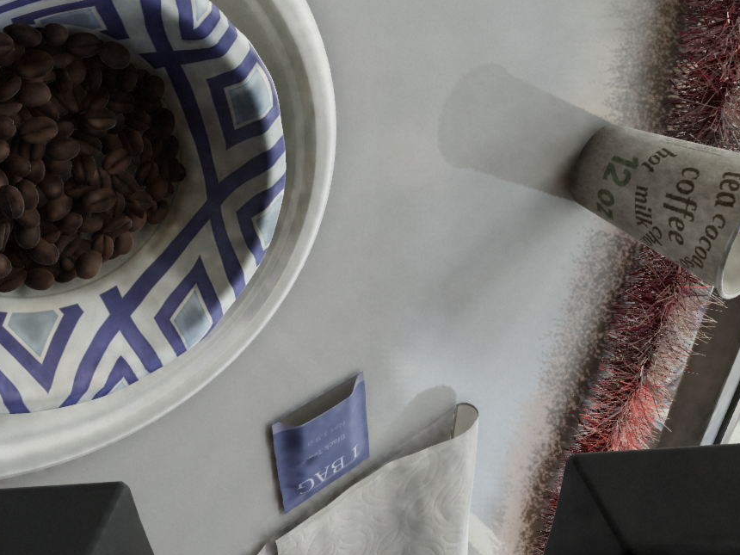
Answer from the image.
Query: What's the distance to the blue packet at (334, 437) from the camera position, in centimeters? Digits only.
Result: 39.4
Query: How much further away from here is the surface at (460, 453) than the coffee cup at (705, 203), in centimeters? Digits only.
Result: 9.9
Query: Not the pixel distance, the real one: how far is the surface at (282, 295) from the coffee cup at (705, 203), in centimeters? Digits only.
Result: 24.6
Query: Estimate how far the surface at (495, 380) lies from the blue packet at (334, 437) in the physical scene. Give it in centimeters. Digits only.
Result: 16.3
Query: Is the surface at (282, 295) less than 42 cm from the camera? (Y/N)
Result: Y
